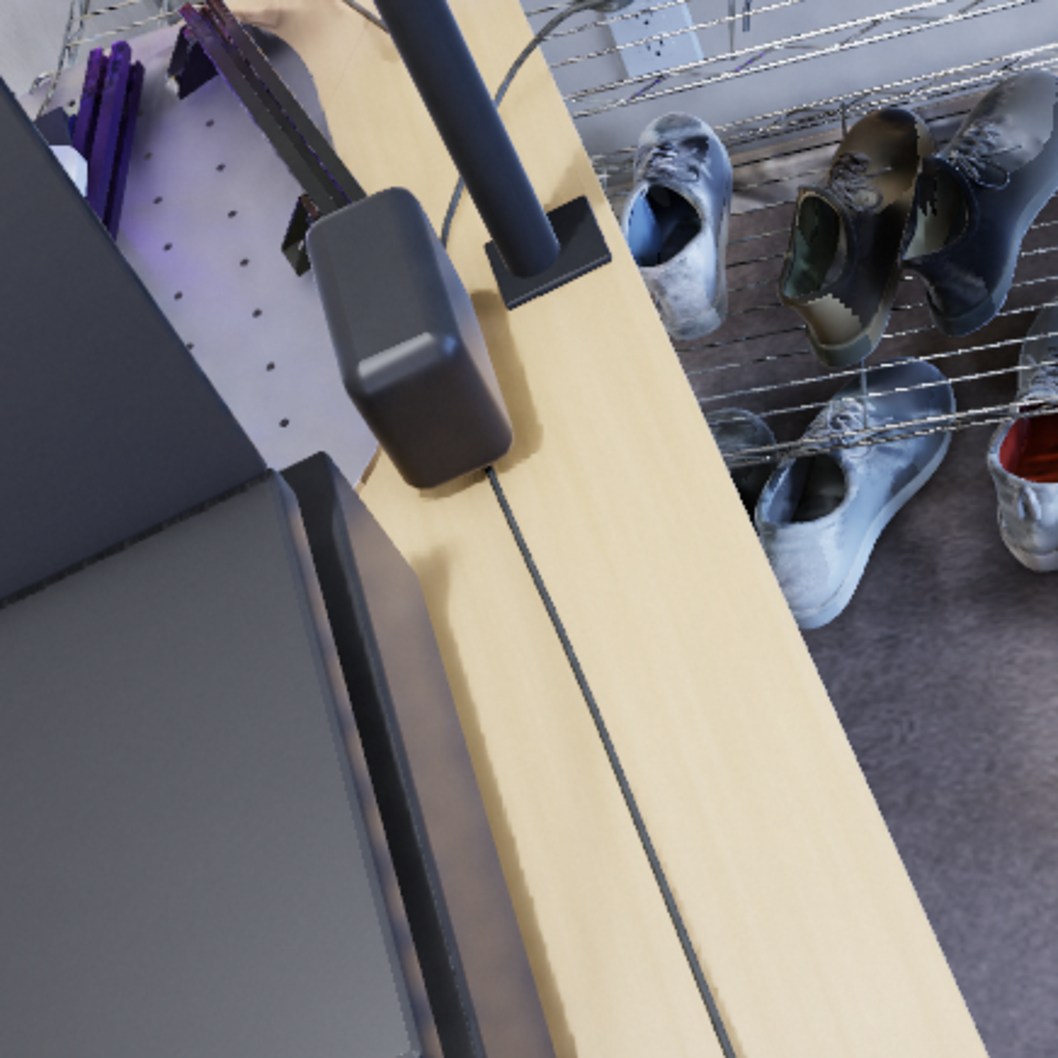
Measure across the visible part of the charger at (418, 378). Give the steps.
True size ≈ 13.1 cm
Opposite edges: (359, 200), (452, 480)
Apparent size = √((452 - 359)² + (480 - 200)²) = 295 px
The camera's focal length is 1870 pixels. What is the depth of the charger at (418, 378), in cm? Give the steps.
Distance = focal length · true size / apparent size = 1870 · 13.1 / 295 = 83.0 cm
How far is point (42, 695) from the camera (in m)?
0.699
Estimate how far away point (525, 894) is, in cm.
74.4
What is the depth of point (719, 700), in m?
0.751
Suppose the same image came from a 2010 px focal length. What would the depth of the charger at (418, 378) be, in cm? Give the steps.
Distance = focal length · true size / apparent size = 2010 · 13.1 / 295 = 89.3 cm
